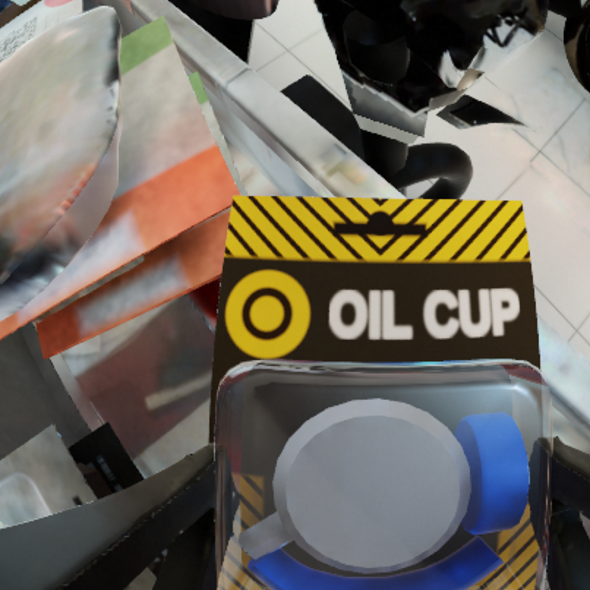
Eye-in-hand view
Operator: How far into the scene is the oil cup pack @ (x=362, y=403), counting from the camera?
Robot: Roughly 6.8 cm.
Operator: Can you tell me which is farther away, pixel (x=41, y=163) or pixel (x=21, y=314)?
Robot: Pixel (x=21, y=314).
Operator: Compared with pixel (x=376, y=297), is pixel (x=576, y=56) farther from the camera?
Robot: Yes.
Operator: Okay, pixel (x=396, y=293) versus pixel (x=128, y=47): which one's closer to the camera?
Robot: Pixel (x=396, y=293).
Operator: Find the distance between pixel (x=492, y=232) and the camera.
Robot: Roughly 10.1 cm.
